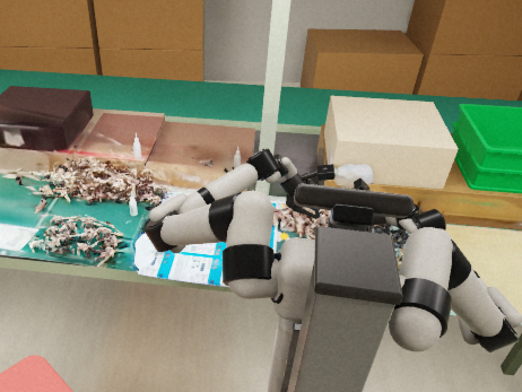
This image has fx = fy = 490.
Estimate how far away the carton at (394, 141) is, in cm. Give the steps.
True size ≈ 41.3 cm
Edges: (324, 136), (457, 147)
Size in pixels = √((457 − 324)² + (147 − 136)²) = 133 px
Depth = focal length × true size / size in pixels = 490 × 41.3 / 133 = 152.2 cm
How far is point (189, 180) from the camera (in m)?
1.643
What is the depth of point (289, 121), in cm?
205.0
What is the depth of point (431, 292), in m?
0.803
